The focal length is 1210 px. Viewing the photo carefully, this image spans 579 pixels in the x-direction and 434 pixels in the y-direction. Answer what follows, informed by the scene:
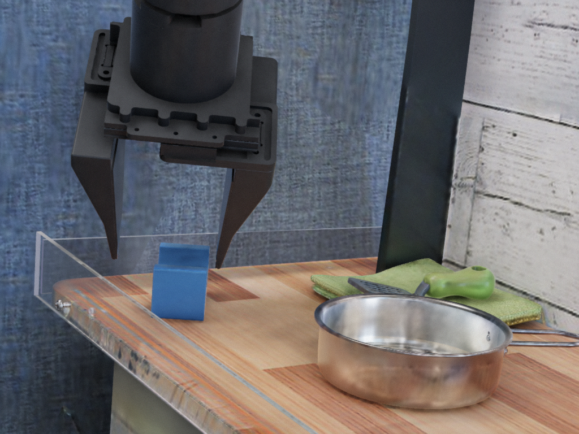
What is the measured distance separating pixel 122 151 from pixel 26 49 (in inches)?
4.92

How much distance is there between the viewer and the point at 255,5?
0.83 m

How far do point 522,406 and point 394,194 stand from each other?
0.21 m

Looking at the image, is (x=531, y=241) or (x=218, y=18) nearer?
(x=218, y=18)

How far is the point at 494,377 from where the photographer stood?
586 millimetres

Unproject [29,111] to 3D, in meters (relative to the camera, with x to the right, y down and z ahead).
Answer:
(-0.165, -0.067, 0.766)

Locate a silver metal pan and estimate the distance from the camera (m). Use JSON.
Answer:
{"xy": [450, 357], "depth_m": 0.563}

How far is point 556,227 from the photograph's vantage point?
2.334 ft

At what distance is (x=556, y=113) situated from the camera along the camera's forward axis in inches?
27.86

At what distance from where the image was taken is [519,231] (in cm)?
73.9

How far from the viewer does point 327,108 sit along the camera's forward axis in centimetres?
88.1

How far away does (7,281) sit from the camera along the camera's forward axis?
2.576 feet

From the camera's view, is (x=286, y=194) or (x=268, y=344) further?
(x=286, y=194)

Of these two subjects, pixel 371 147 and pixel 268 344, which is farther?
pixel 371 147

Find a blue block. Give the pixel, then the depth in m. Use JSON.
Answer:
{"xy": [186, 261], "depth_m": 0.717}

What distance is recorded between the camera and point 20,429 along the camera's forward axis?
2.671 ft

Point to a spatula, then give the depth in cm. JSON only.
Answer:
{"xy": [471, 281], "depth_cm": 72.6}

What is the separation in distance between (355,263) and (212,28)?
275mm

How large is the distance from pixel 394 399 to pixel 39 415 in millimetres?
337

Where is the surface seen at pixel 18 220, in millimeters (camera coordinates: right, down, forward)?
(-175, 2, 779)
